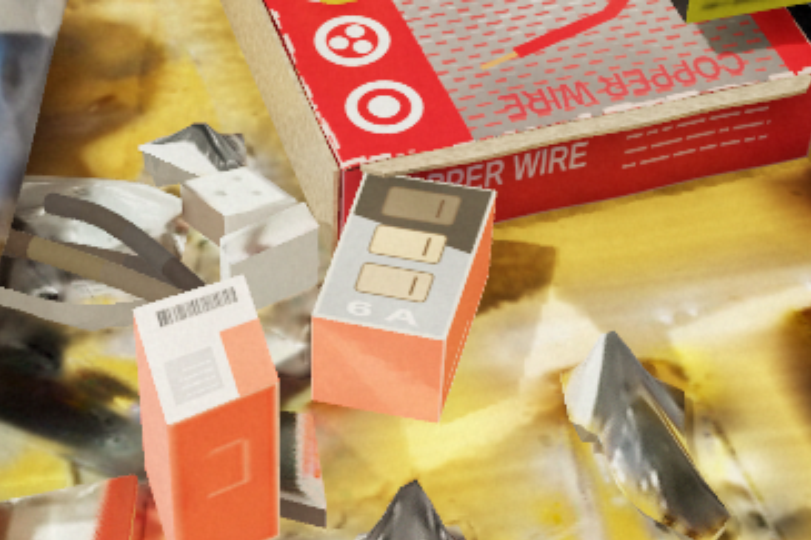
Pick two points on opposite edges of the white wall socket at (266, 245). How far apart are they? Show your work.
True span ≈ 6.3 cm
Opposite edges: (218, 173), (297, 291)
Span in pixels = sqrt((297 - 218)^2 + (291 - 173)^2) = 142 px
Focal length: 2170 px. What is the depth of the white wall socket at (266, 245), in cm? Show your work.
Distance from the camera = focal length * true span / span in pixels = 2170 * 6.3 / 142 = 96.3 cm
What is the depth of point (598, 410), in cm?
85.4
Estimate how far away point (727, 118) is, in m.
0.95
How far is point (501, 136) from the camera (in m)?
0.91
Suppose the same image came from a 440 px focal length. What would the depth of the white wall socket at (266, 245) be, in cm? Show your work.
Distance from the camera = focal length * true span / span in pixels = 440 * 6.3 / 142 = 19.5 cm
